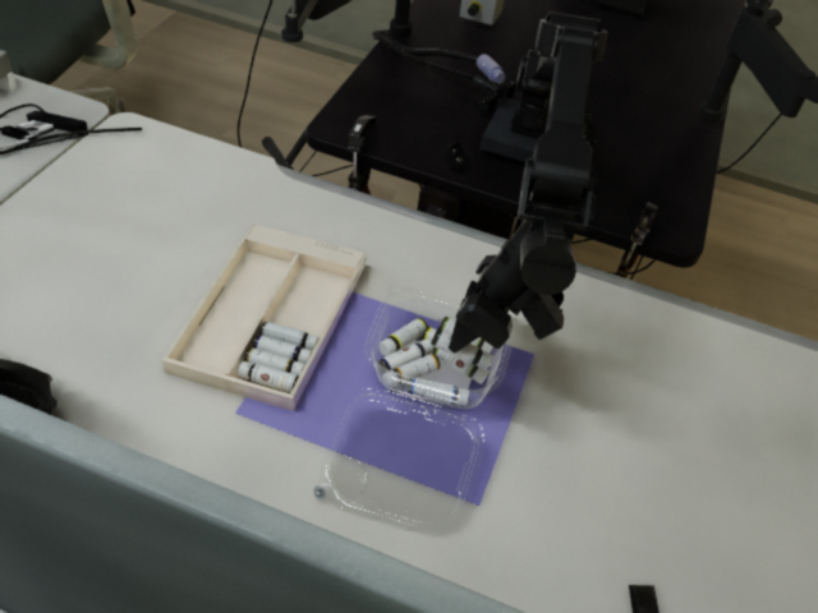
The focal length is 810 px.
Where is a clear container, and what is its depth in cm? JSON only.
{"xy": [422, 470], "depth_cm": 95.6}
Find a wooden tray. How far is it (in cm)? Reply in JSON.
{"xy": [303, 266], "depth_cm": 119.7}
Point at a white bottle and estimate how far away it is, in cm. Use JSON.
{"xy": [472, 358], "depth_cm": 100.0}
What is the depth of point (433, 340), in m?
1.004
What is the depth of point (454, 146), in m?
1.344
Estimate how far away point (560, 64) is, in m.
0.937
